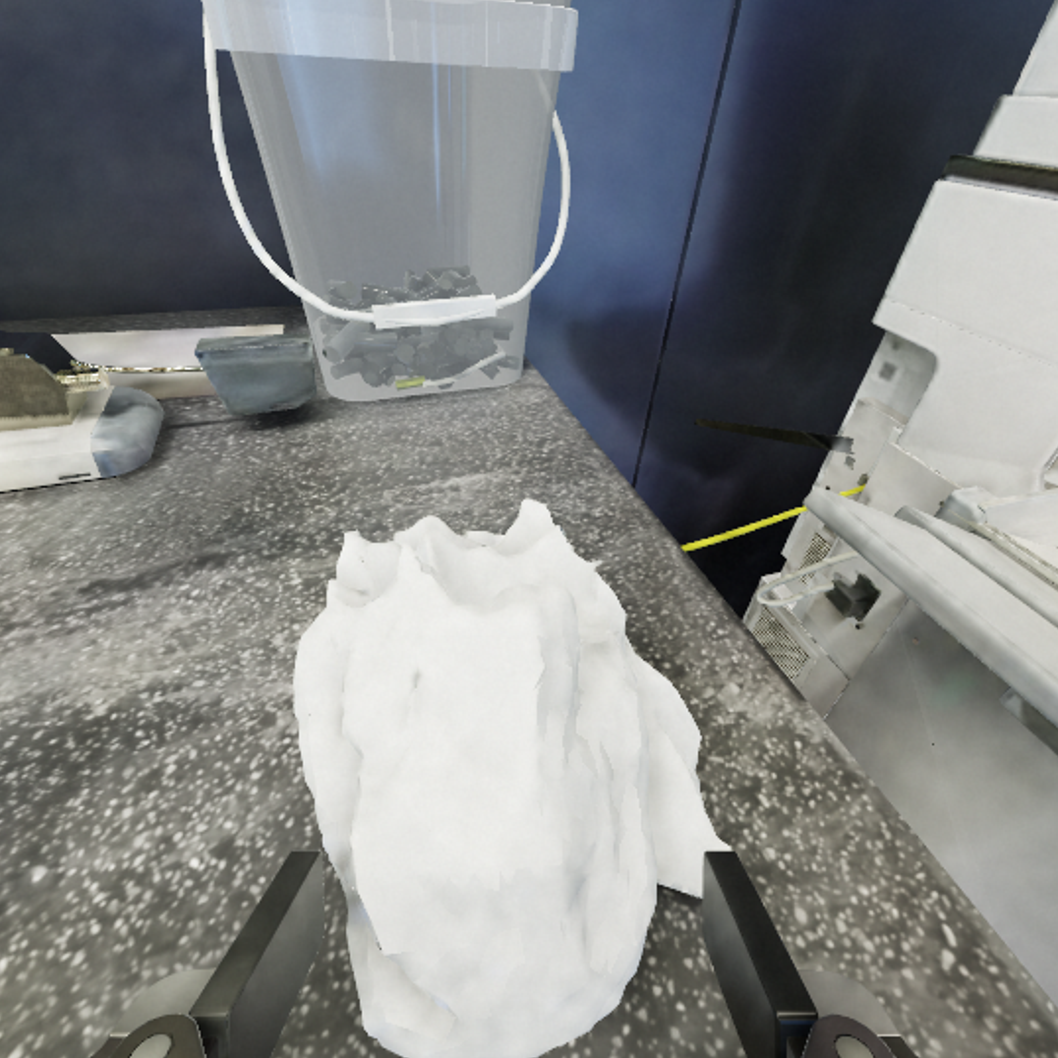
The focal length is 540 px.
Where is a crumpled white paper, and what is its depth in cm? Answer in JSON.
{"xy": [575, 775], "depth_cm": 12.4}
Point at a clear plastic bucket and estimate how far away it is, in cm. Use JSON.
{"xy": [362, 89], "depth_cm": 26.9}
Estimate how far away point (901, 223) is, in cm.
73.6
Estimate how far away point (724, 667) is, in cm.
22.9
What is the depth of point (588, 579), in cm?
18.6
